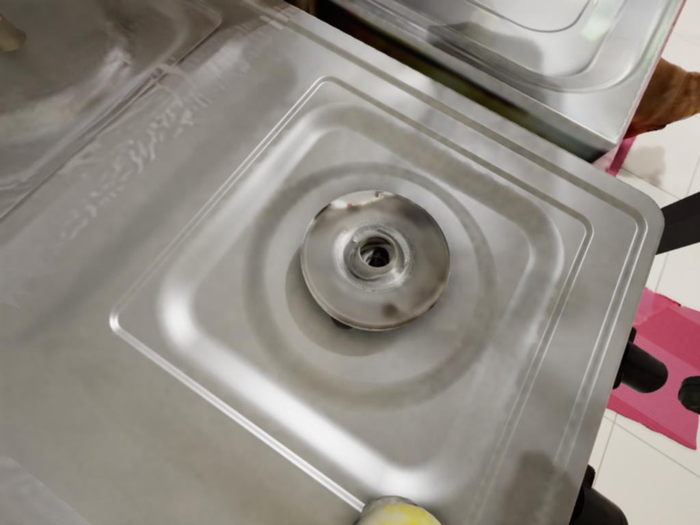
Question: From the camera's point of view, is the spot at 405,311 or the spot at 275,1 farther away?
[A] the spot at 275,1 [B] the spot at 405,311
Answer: A

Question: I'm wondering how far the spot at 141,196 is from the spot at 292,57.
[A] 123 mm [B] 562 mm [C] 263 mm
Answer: A

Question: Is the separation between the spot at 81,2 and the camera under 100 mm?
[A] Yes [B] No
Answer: B

